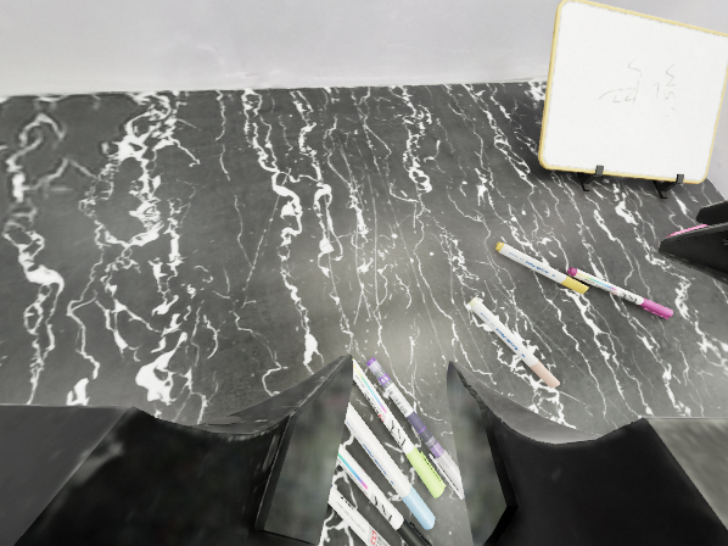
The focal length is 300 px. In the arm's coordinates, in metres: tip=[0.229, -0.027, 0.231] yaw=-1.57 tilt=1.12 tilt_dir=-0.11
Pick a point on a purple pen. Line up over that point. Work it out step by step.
Purple pen: at (406, 406)
Spot straight below the gripper: (366, 379)
Gap right in the image ~ 0.037 m
Gap up in the image ~ -0.022 m
Image right, in the arm's axes = (cos(yaw), sin(yaw)) = (cos(-1.57), sin(-1.57)) = (0.001, -1.000)
Image up, in the arm's axes = (-sin(yaw), cos(yaw)) = (1.000, 0.001)
Move = gap right * image right + gap up * image up = 0.037 * (0.001, -1.000) + (-0.022) * (1.000, 0.001) = (-0.022, -0.037) m
Target = tip + move = (0.229, -0.027) + (-0.022, -0.037) = (0.207, -0.064) m
Distance to move = sqrt((-0.022)**2 + (-0.037)**2) = 0.043 m
Lined up to begin with (within 0.02 m)? 0.043 >= 0.02, so no
